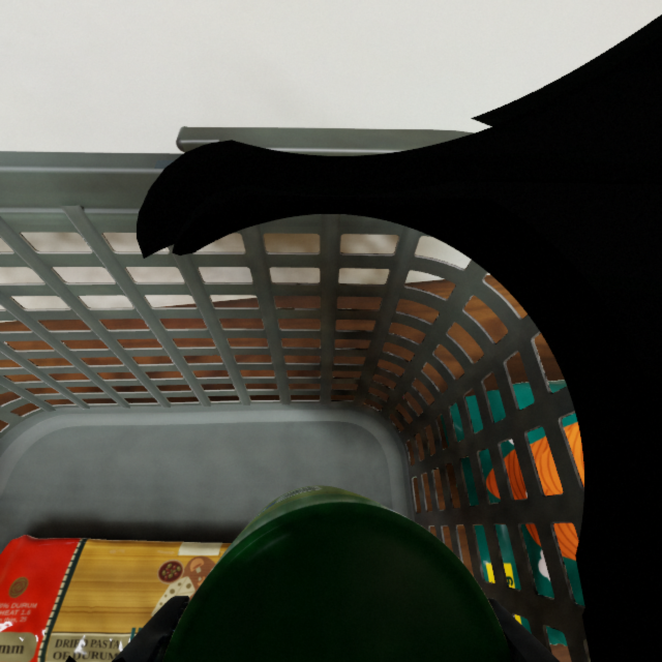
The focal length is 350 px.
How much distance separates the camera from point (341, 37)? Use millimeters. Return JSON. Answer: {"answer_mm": 219}
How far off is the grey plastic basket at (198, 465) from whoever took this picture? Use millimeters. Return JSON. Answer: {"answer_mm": 313}
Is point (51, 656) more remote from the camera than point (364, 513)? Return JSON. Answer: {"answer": true}
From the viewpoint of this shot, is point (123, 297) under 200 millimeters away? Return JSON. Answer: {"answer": false}
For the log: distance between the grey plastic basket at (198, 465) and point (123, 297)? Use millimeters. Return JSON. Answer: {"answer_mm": 214}
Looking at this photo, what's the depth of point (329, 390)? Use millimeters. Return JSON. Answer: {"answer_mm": 302}
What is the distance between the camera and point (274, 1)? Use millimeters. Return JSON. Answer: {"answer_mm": 200}
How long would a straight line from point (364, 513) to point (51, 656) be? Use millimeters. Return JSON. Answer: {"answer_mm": 299}
